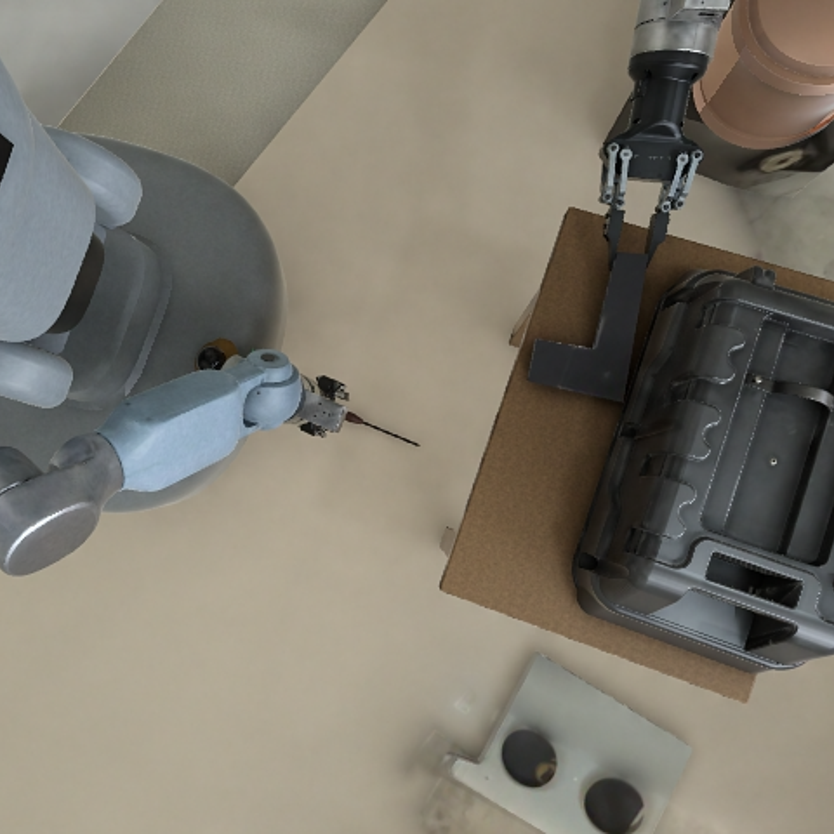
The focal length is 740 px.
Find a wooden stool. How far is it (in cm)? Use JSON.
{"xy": [516, 570], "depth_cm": 77.4}
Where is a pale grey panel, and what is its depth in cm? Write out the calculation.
Position in the image: (556, 772)
Endpoints: (533, 826), (612, 697)
Apparent size = √((612 - 533)² + (826 - 697)²) = 151 px
Physical size ≈ 23.5 cm
Depth = focal length × physical size / apparent size = 740 × 23.5 / 151 = 115.2 cm
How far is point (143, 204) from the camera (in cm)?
108.5
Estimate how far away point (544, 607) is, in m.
0.767
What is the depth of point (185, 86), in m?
1.380
